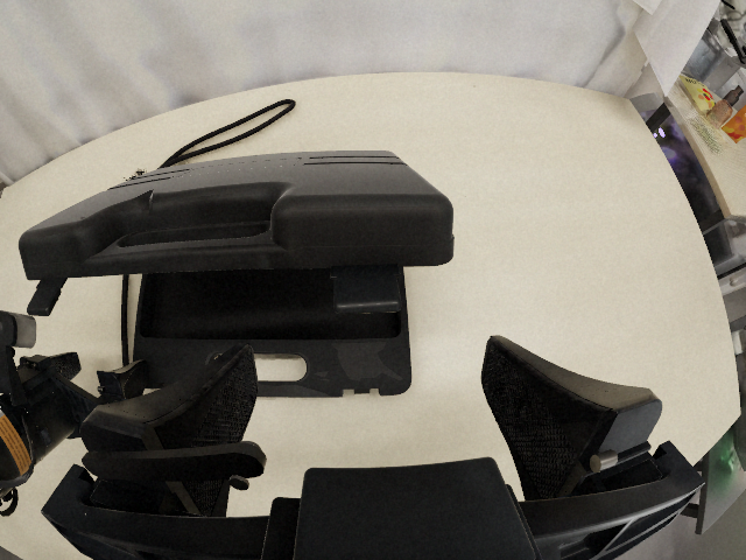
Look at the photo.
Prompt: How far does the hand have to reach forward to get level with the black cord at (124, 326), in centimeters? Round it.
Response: 16 centimeters

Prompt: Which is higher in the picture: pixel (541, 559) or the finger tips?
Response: The finger tips

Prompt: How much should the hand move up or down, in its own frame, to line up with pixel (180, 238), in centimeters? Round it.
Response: Up: 4 centimeters

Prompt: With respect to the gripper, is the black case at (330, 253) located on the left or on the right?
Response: Left

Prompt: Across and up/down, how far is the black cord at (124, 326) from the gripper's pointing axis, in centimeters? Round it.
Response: Left: 27 centimeters and down: 7 centimeters

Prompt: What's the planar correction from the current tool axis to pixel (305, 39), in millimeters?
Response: Left: 77 millimeters and up: 271 millimeters

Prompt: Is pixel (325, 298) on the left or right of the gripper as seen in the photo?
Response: Left

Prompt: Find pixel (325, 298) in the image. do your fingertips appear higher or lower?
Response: Lower

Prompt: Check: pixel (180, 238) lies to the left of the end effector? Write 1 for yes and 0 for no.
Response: 1

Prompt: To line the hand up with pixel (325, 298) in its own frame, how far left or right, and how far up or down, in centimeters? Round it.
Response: Left: 4 centimeters and down: 5 centimeters

